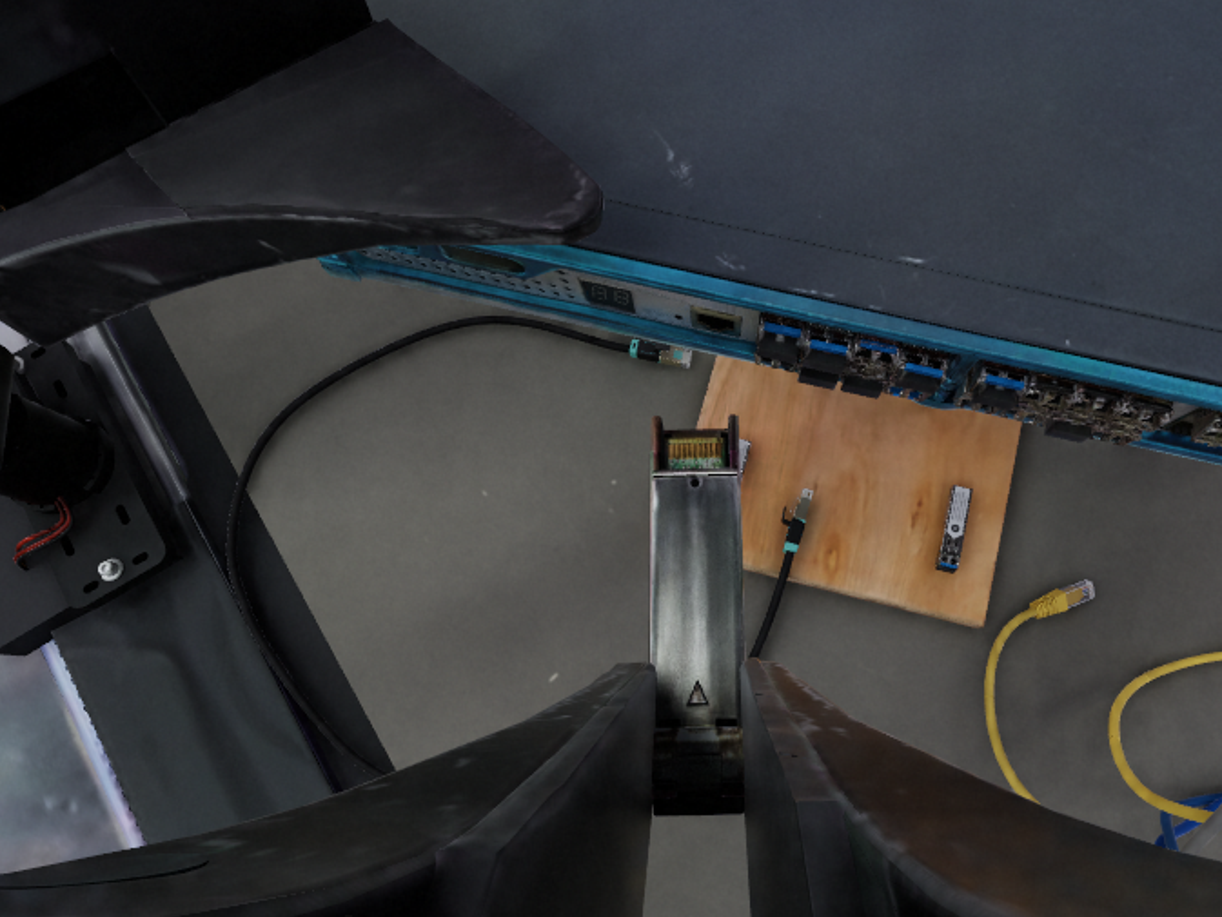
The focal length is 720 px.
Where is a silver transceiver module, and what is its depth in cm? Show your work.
Location: (687, 576)
Edges: (697, 428), (697, 814)
Apparent size = 814 − 428 = 386 px
True size ≈ 5.7 cm
Depth = focal length × true size ÷ apparent size = 720 × 5.7 ÷ 386 = 10.6 cm
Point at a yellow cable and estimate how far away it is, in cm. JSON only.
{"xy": [1202, 818], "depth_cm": 30.8}
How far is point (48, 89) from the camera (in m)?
0.145
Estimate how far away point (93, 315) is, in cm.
14.8
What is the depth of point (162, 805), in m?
0.467
